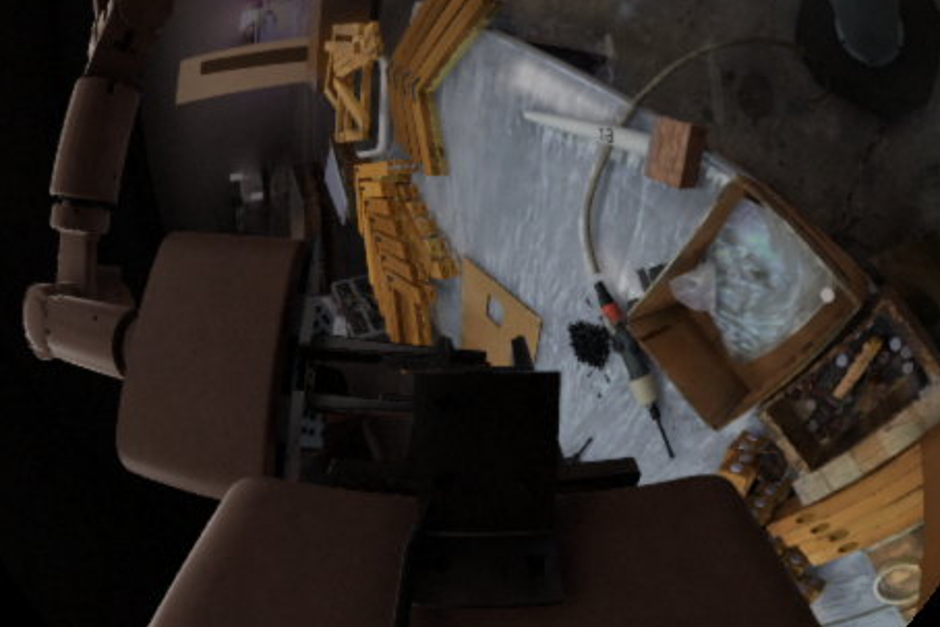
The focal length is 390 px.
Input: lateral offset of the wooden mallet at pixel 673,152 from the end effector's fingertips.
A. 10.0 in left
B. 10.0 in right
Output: B
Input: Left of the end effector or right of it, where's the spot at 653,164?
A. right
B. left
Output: A
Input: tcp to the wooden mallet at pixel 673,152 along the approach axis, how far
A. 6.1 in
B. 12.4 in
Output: B
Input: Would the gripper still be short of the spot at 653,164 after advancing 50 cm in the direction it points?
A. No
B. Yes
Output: A
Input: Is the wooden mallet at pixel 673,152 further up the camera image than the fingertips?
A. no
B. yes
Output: B
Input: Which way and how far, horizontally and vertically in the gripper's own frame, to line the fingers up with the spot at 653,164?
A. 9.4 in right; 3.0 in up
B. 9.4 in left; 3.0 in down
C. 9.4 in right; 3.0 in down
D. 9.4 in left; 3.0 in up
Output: A
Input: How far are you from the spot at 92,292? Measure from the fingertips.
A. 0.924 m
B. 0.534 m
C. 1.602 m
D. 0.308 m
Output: D
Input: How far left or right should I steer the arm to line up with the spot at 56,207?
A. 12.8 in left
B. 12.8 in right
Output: A
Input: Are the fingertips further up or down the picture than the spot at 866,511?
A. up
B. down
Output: A
